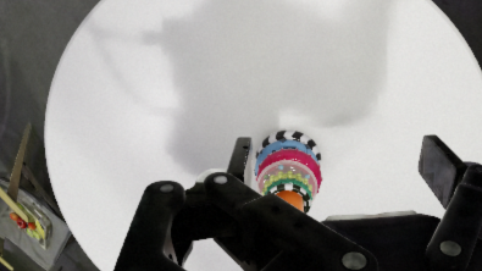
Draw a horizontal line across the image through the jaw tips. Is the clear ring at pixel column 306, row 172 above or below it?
below
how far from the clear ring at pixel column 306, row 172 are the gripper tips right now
10 in
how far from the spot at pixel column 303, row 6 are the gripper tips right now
13 in
